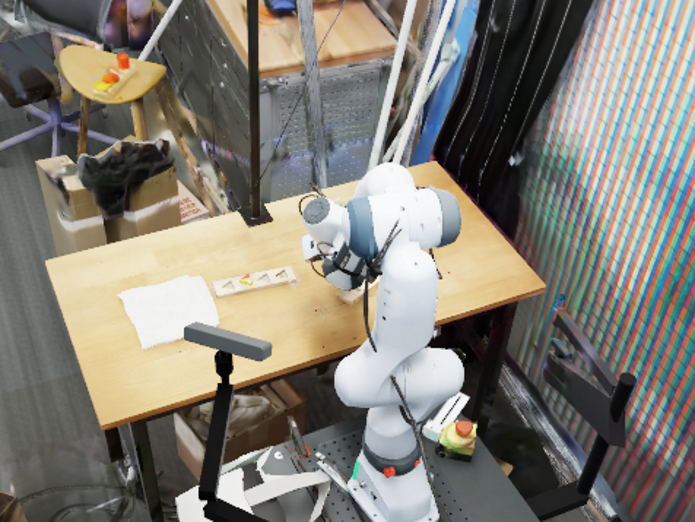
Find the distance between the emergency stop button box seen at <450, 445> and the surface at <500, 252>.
0.7 metres
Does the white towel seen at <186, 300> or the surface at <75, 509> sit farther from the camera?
the surface at <75, 509>
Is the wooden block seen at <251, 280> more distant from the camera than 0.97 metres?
yes
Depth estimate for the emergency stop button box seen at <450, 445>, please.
2.1 metres
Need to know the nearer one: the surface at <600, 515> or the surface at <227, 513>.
the surface at <227, 513>
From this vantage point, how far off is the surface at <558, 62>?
2.5 metres
